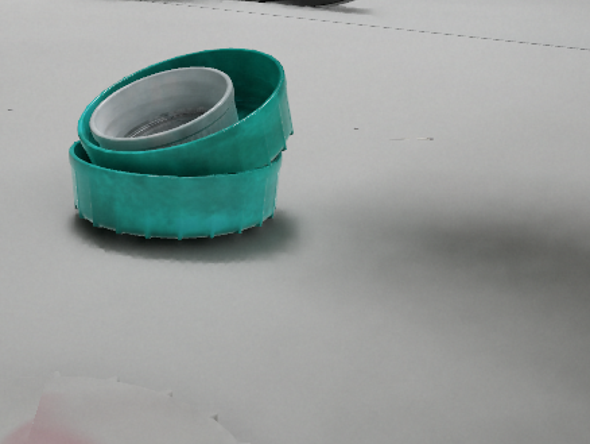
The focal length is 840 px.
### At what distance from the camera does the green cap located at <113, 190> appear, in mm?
Roughly 146 millimetres

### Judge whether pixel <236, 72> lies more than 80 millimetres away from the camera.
Yes

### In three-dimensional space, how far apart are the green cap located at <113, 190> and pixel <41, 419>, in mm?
Roughly 79 millimetres

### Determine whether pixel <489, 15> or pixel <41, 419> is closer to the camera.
Pixel <41, 419>

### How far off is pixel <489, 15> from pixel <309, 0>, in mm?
Roughly 149 millimetres

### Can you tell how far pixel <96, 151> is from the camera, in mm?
Roughly 150 millimetres

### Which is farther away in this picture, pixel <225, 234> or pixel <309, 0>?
Pixel <309, 0>

